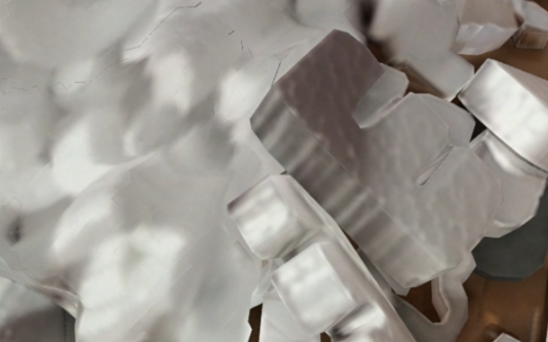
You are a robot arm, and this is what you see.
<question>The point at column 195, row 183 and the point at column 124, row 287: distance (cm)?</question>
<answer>around 3.3 centimeters</answer>
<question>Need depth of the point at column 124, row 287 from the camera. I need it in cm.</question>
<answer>around 19.2 centimeters</answer>
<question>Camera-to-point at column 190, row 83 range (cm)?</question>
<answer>around 19.9 centimeters</answer>
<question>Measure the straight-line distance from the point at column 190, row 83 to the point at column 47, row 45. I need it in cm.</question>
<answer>around 4.6 centimeters</answer>
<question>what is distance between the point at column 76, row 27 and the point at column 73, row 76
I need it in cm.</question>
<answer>around 1.4 centimeters</answer>
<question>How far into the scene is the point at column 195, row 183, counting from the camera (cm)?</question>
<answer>around 20.7 centimeters</answer>
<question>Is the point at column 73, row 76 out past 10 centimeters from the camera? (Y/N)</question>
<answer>Y</answer>
